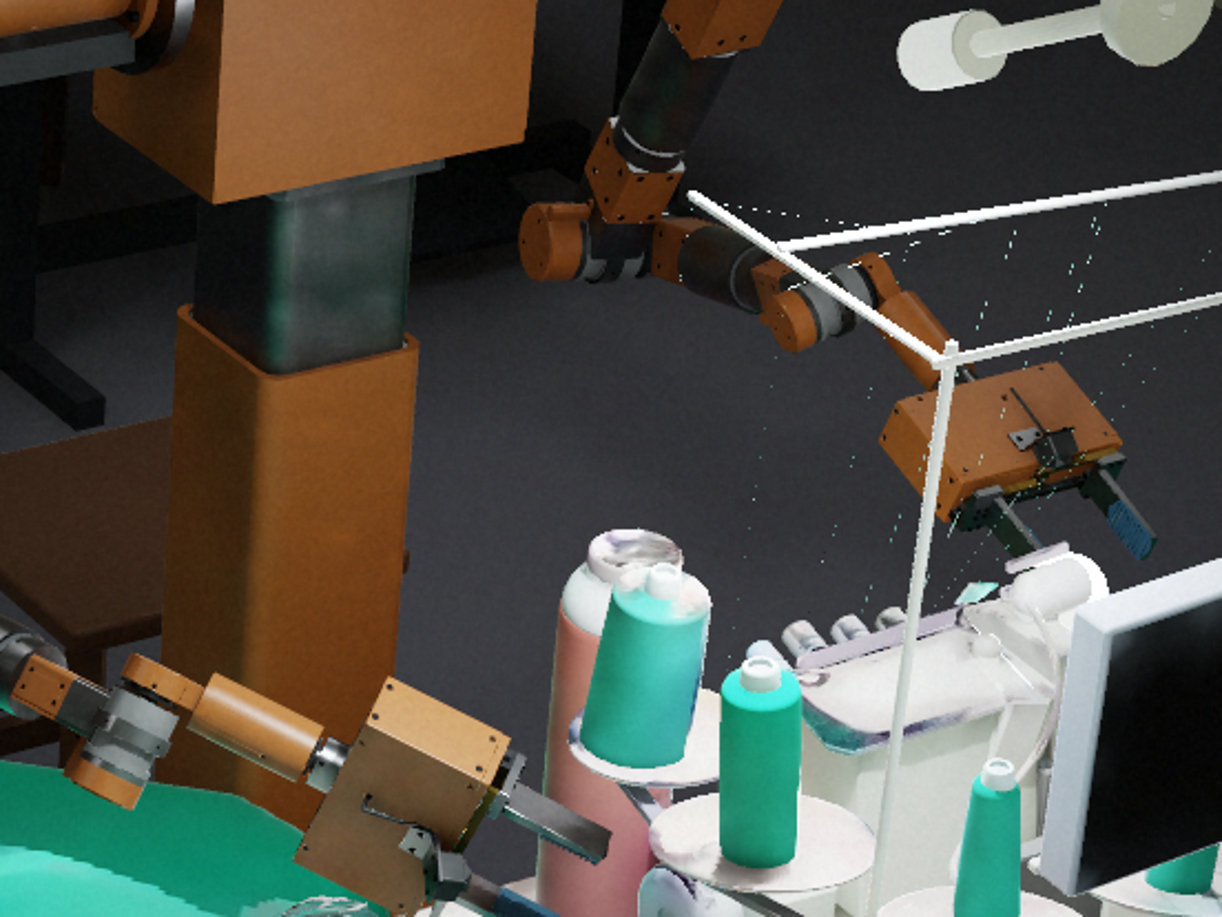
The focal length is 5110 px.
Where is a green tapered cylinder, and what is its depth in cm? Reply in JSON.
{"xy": [997, 798], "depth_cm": 290.8}
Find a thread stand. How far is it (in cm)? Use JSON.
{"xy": [824, 858], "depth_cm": 298.3}
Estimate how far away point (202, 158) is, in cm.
361.9
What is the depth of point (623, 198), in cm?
403.3
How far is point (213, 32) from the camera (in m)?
3.569
